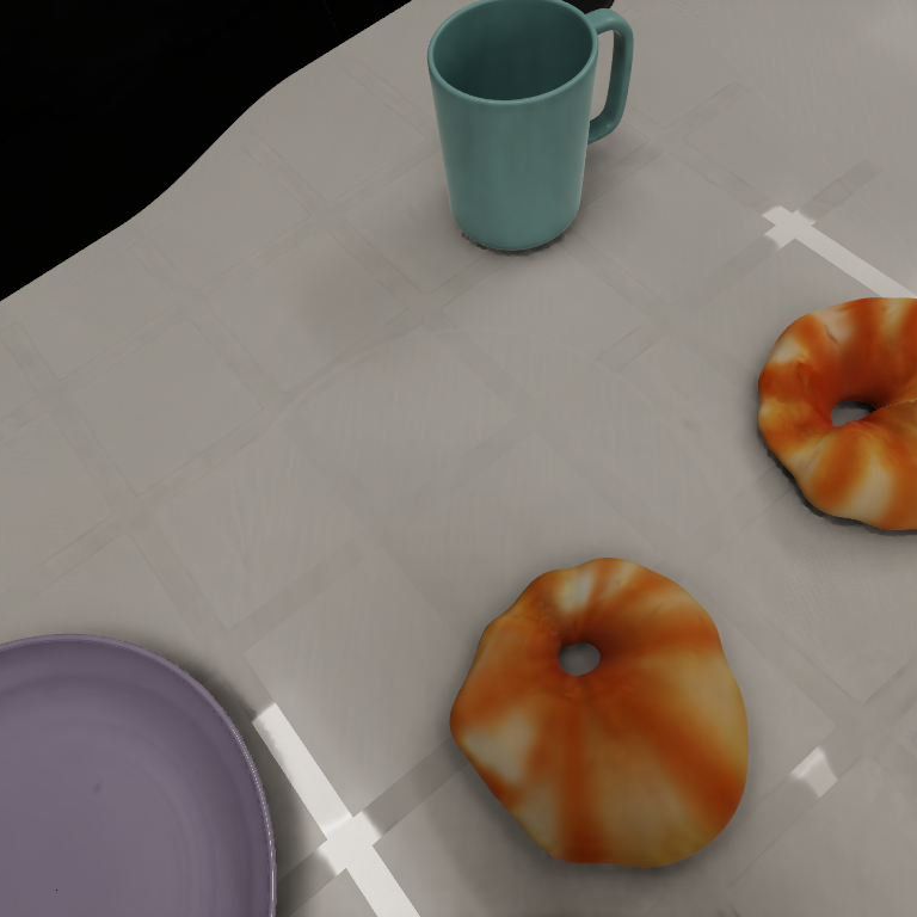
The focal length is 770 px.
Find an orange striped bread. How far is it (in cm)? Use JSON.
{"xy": [882, 473], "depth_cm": 30.3}
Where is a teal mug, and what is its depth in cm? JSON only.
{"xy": [502, 140], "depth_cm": 34.6}
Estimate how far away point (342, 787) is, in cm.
30.3
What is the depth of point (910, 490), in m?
0.301
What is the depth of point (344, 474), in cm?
36.6
